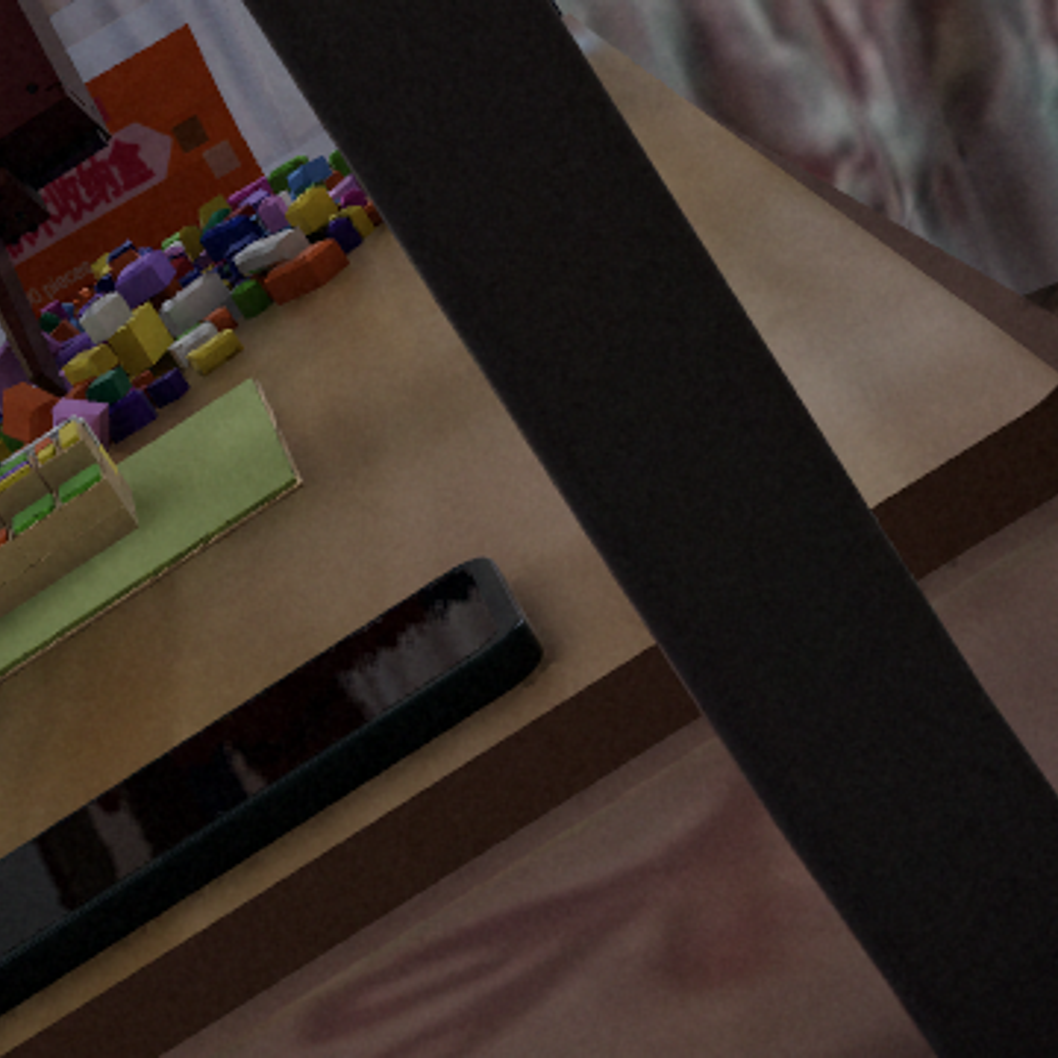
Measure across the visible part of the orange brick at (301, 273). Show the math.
Physical size ≈ 2.9 cm
Endpoints: (270, 293), (343, 249)
Size in pixels = sqrt((343 - 270)^2 + (293 - 249)^2) = 85 px
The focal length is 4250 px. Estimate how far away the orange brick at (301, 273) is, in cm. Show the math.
Depth = focal length * physical size / size in pixels = 4250 * 2.9 / 85 = 145.0 cm
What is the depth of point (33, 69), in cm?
147.0
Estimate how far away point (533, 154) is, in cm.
54.3
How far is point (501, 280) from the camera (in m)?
0.546
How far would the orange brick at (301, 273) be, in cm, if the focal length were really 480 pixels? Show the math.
Depth = focal length * physical size / size in pixels = 480 * 2.9 / 85 = 16.4 cm
